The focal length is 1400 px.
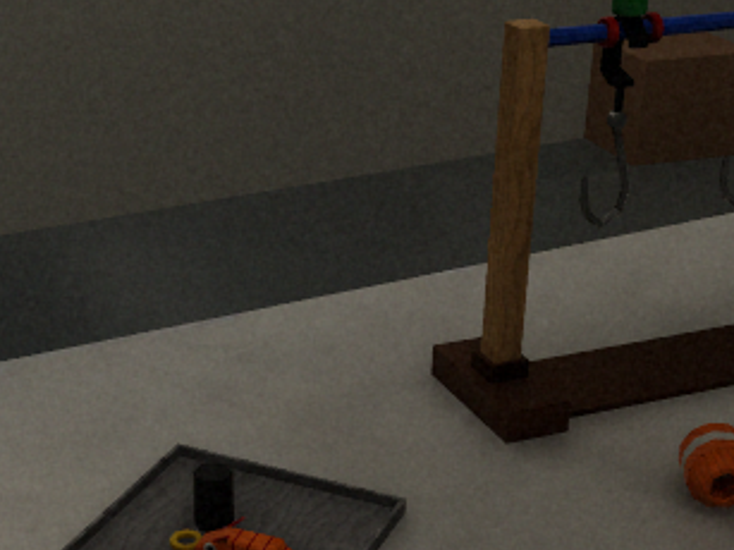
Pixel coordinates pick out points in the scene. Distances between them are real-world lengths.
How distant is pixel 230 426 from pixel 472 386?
0.418 feet

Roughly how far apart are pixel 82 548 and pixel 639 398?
31.0 cm

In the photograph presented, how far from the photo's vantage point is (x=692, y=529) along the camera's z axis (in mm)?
636

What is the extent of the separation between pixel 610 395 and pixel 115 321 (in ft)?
6.26

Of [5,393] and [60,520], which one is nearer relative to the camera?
[60,520]

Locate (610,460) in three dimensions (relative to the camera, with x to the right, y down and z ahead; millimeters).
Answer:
(120, 92, 692)

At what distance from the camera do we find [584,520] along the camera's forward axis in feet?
2.10

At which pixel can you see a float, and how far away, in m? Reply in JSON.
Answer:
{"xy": [704, 453], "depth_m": 0.643}

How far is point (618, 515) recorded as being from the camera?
0.65 meters

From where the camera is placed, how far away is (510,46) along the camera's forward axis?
2.194 ft

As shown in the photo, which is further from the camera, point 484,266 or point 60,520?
point 484,266

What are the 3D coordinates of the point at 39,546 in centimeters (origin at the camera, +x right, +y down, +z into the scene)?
(-14.5, 12.0, 60.6)

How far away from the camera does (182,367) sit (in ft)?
2.54

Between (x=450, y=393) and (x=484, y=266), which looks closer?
(x=450, y=393)

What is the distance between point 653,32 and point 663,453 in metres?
0.20

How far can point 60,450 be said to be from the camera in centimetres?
68.4

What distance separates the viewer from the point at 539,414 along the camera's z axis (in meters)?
0.70

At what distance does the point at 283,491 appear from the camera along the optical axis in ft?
2.13
